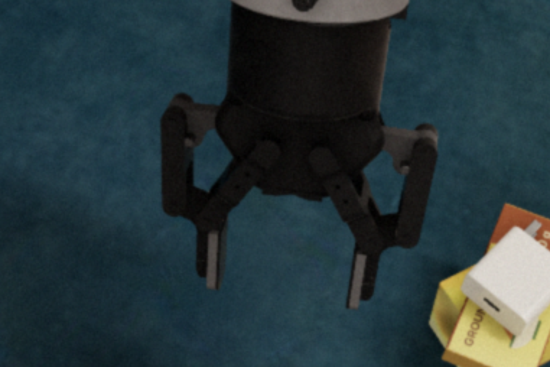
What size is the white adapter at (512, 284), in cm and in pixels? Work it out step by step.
Real span ~ 5.6 cm
Opposite edges: (485, 311), (547, 250)
Apparent span = sqrt((547 - 485)**2 + (311 - 250)**2) = 87 px
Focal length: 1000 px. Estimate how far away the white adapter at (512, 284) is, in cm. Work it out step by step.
Depth = focal length * real span / apparent span = 1000 * 5.6 / 87 = 64.4 cm
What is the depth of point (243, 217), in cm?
80.0
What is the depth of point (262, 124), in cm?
48.8
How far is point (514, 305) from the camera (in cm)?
63.6
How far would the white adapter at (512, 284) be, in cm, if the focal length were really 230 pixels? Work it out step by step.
Depth = focal length * real span / apparent span = 230 * 5.6 / 87 = 14.8 cm
